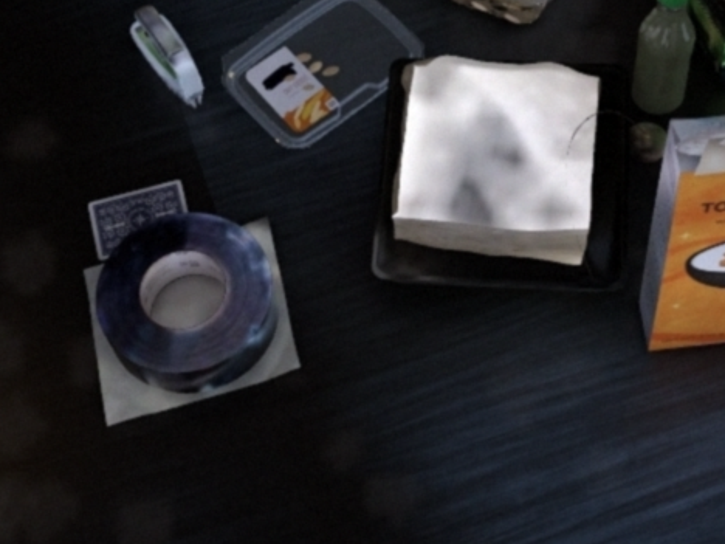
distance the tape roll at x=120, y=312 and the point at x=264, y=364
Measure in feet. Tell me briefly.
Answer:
Somewhere around 0.4 ft.
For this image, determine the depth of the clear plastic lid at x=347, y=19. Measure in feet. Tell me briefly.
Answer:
The camera is 5.0 ft from the clear plastic lid at x=347, y=19.
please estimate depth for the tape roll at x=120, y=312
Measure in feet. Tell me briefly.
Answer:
I'd estimate 4.4 ft.
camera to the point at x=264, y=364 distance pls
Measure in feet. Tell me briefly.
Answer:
Maybe 4.5 ft.
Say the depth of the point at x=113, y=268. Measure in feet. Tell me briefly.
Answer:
The depth is 4.5 ft.
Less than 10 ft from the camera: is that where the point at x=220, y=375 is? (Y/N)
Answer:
Y
